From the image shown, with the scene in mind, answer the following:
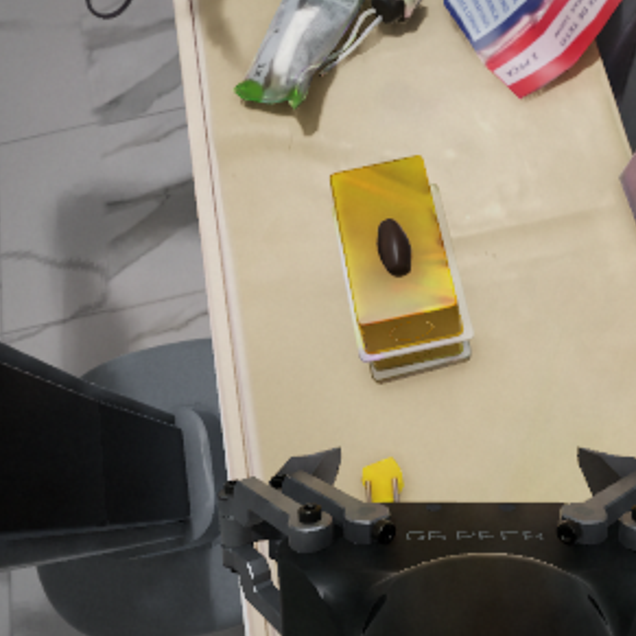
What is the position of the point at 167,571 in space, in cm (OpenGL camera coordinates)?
(-23.9, -45.5, -93.5)

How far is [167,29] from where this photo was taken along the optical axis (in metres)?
1.727

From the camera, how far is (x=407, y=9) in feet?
1.420

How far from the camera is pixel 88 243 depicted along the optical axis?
5.105 ft

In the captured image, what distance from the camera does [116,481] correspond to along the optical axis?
27.12 inches

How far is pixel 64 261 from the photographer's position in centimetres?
155.8

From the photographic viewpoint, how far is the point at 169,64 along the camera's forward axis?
1.683 m

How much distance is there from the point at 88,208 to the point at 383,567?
162.5cm

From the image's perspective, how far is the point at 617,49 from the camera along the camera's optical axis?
17.32 inches

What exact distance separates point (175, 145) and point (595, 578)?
64.04 inches

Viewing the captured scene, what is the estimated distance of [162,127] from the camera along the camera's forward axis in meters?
1.617

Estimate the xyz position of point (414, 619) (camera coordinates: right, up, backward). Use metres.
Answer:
(0.016, -0.047, -0.072)
